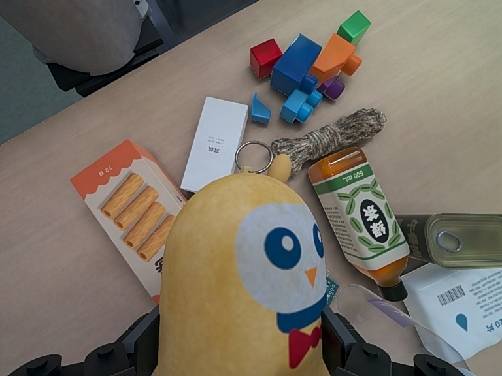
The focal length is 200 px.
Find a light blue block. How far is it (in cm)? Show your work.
Location: (296, 103)
Edges: (286, 100), (309, 116)
Apparent size = sqrt((309 - 286)^2 + (116 - 100)^2) = 28 px
Actual size: about 3.8 cm
Distance = focal length * actual size / apparent size = 200 * 3.8 / 28 = 27.1 cm
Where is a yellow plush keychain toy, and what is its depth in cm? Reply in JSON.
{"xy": [262, 299], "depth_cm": 8.7}
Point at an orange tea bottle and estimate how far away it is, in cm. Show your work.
Location: (359, 213)
Edges: (331, 155), (393, 285)
Apparent size = sqrt((393 - 331)^2 + (285 - 155)^2) = 144 px
Actual size: about 17.6 cm
Distance = focal length * actual size / apparent size = 200 * 17.6 / 144 = 24.4 cm
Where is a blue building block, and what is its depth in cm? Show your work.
Location: (297, 63)
Edges: (281, 56), (318, 80)
Apparent size = sqrt((318 - 281)^2 + (80 - 56)^2) = 44 px
Actual size: about 6.2 cm
Distance = focal length * actual size / apparent size = 200 * 6.2 / 44 = 28.2 cm
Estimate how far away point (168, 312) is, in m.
0.09
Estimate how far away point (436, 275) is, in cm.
26.0
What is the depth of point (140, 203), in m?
0.24
